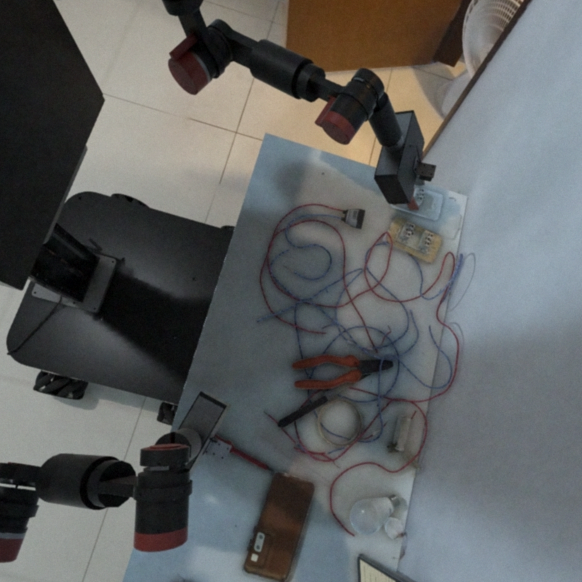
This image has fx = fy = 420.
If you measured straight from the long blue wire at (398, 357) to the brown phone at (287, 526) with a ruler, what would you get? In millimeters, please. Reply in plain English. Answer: Just about 366 mm.
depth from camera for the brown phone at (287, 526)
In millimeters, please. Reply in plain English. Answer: The camera is 730 mm from the brown phone at (287, 526).
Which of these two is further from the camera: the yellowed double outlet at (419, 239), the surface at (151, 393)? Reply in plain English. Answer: I'd go with the surface at (151, 393).
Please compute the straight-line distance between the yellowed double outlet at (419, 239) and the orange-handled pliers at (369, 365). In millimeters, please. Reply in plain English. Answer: About 287 mm, straight-line.
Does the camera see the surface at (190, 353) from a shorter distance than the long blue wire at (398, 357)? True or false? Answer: false
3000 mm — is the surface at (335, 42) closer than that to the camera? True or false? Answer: true
